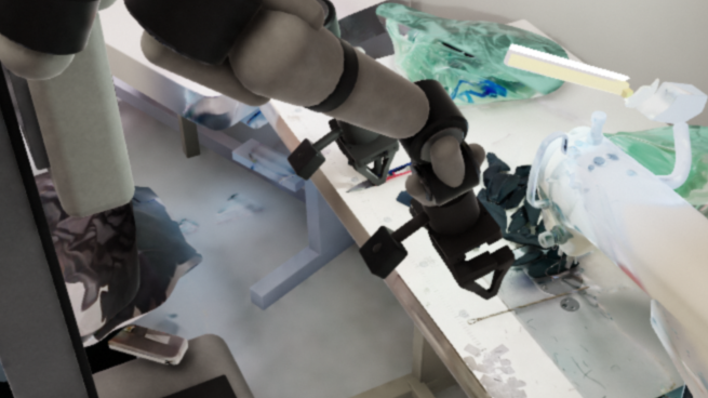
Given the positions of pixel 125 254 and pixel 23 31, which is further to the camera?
pixel 125 254

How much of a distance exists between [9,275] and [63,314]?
12.0cm

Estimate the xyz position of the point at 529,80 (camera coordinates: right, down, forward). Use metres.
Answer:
(0.283, -0.192, 1.509)

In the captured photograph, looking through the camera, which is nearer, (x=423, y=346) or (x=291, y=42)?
(x=291, y=42)

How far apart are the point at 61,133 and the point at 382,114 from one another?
0.459 m

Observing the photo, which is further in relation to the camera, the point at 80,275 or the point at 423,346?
the point at 423,346

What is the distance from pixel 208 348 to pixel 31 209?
0.710m

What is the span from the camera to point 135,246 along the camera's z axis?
166.9 centimetres

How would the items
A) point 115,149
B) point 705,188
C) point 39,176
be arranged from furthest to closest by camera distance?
point 39,176 → point 705,188 → point 115,149

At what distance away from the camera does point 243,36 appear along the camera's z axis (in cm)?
68.8

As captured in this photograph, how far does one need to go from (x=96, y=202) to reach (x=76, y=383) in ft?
1.182

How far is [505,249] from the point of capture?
99.6 centimetres

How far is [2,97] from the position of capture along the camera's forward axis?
3.478ft

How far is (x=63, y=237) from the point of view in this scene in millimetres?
1595

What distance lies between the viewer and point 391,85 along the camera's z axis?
79.3 centimetres

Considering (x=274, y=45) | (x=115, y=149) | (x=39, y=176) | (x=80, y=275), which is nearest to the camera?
(x=274, y=45)

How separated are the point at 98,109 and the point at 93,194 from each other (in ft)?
0.398

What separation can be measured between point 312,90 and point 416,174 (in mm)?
220

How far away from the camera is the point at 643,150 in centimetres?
128.4

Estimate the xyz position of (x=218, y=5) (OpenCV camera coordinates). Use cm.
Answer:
(-9.5, -13.6, 65.3)

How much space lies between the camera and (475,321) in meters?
1.145

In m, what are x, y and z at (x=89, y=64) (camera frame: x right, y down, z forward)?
(-0.298, -0.152, 1.038)

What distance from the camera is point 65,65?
36.20 inches
